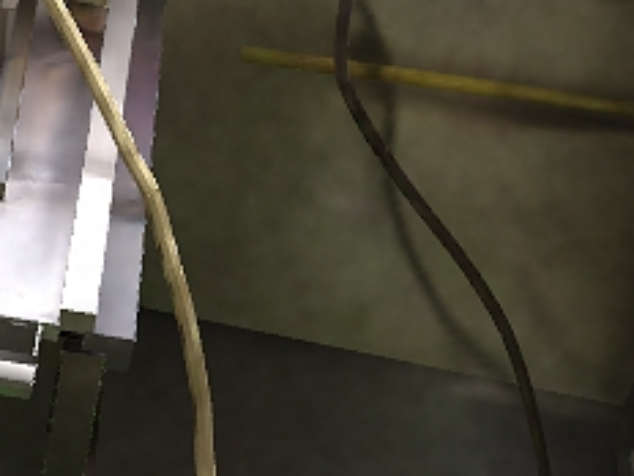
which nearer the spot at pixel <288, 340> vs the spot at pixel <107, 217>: The spot at pixel <107, 217>.
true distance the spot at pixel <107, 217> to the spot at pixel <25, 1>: 38 centimeters.
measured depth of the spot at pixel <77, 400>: 176 centimeters.
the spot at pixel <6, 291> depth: 173 centimeters.
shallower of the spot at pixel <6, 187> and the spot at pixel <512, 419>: The spot at pixel <6, 187>.
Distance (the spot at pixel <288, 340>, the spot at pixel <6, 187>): 120 centimeters.
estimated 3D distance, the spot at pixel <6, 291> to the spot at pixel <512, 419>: 140 centimeters.
